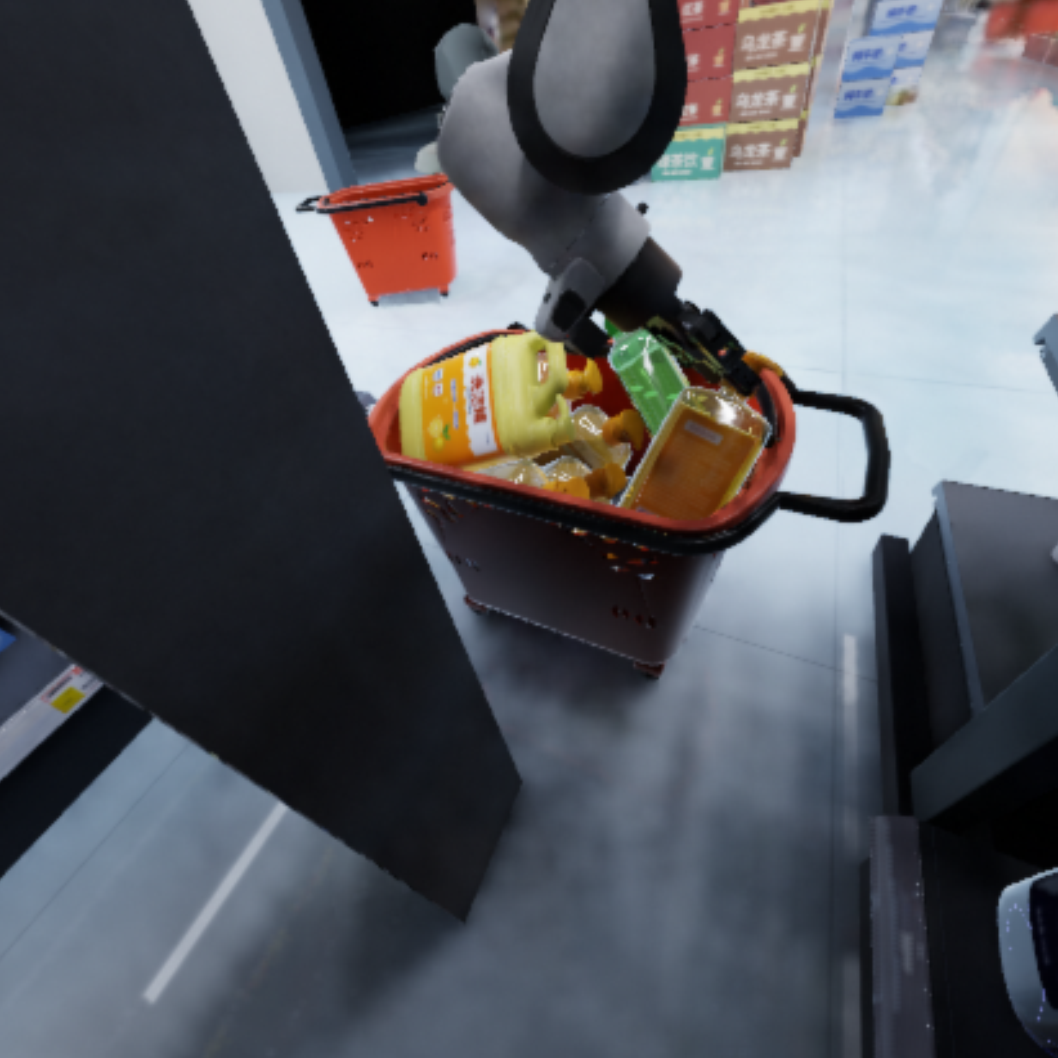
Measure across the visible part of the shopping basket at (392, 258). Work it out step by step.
True span ≈ 43.2 cm
Edges: (371, 182), (390, 293)
Span in pixels = √((390 - 371)² + (293 - 182)²) = 113 px
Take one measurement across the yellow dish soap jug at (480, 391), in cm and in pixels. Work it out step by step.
True span ≈ 13.9 cm
Edges: (472, 350), (496, 465)
Span in pixels = √((496 - 472)² + (465 - 350)²) = 117 px
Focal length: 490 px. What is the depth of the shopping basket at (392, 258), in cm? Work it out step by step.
Depth = focal length · true span / span in pixels = 490 · 43.2 / 113 = 187.3 cm
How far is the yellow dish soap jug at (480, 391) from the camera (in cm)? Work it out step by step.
Depth = focal length · true span / span in pixels = 490 · 13.9 / 117 = 58.2 cm
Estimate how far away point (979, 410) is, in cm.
101.9
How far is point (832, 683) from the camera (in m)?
0.649
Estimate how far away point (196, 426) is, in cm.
17.4
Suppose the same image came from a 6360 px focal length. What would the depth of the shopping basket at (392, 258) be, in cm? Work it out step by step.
Depth = focal length · true span / span in pixels = 6360 · 43.2 / 113 = 2431.4 cm
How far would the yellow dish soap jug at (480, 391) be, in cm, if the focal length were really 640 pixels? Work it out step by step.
Depth = focal length · true span / span in pixels = 640 · 13.9 / 117 = 76.0 cm
